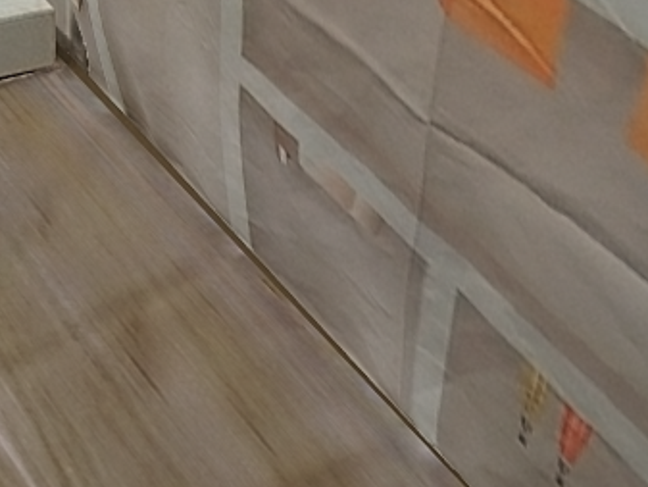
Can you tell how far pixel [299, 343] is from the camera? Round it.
78 cm

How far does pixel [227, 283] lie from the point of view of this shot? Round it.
81 cm

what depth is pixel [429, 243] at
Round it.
65 cm

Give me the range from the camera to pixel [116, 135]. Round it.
91 cm

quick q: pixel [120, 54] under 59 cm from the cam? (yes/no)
no

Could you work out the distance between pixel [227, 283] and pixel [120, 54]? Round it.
17 cm

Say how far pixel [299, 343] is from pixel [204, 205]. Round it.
13 cm

